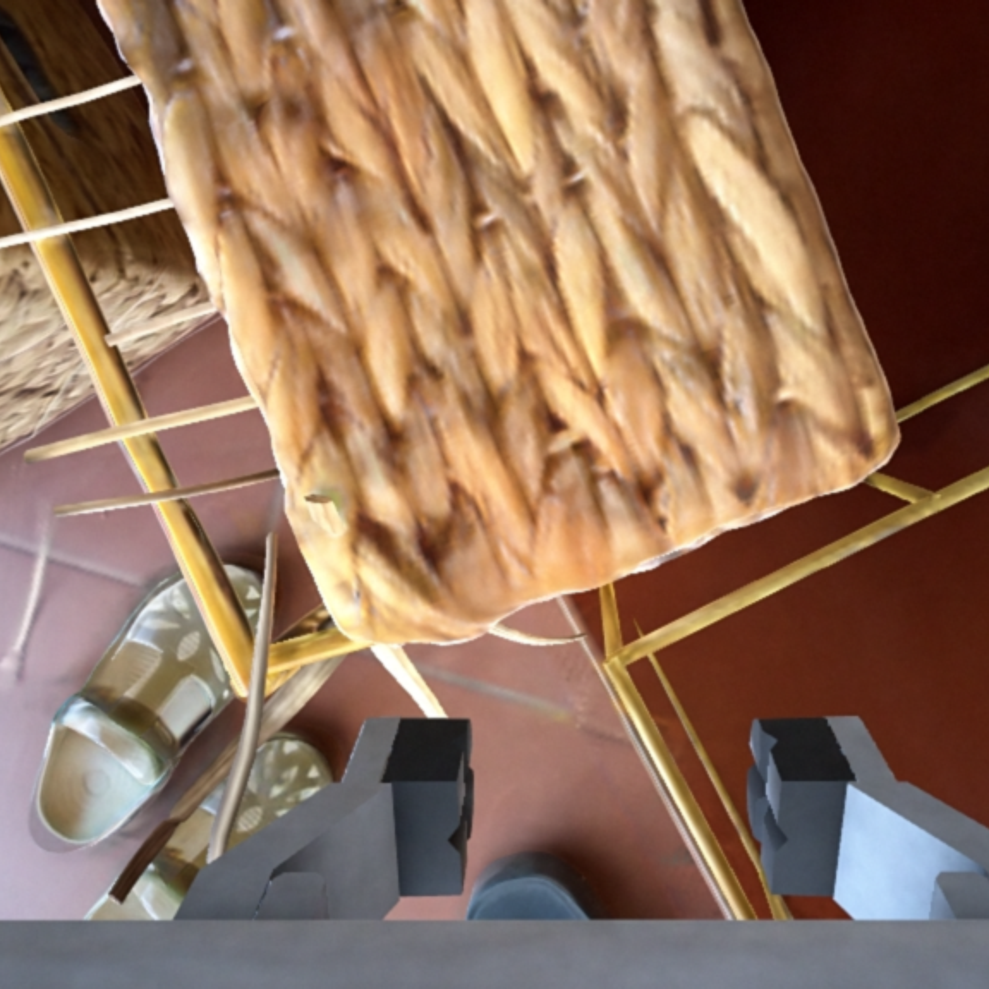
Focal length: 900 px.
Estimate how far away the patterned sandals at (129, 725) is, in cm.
62.2
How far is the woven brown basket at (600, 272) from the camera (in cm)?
21.5
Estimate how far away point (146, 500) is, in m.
0.218
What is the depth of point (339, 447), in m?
0.215
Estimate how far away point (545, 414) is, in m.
0.217
